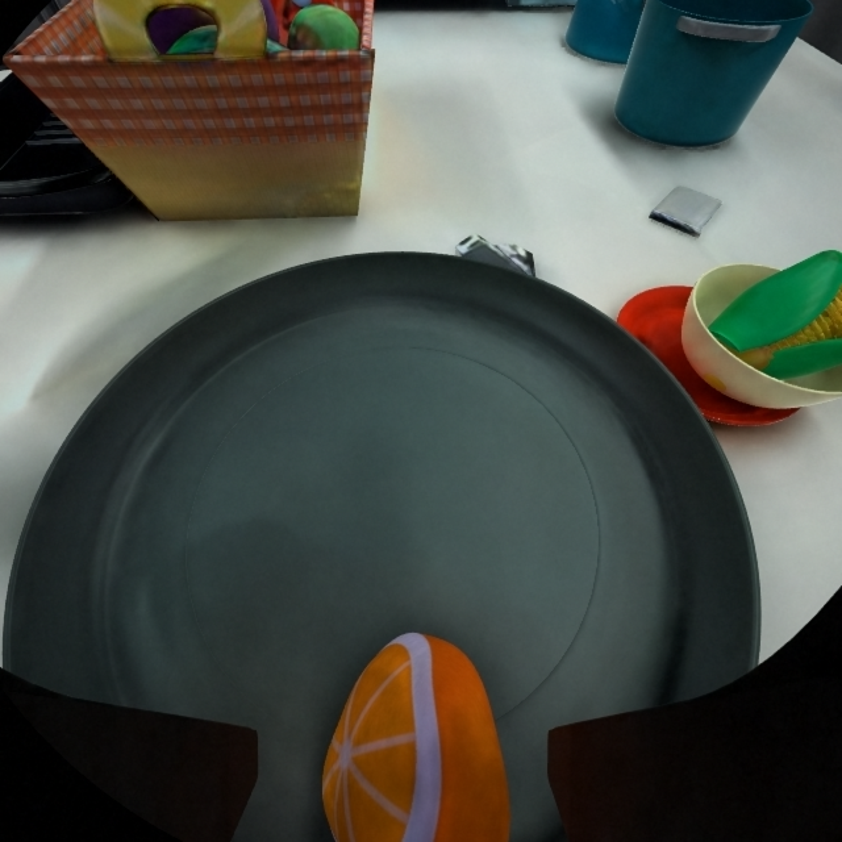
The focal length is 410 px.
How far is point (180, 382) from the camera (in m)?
0.193
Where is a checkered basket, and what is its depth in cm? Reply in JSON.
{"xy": [187, 165], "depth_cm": 25.3}
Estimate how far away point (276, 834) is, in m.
0.119
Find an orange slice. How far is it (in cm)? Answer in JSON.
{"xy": [422, 780], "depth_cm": 9.1}
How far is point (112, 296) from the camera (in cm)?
25.2
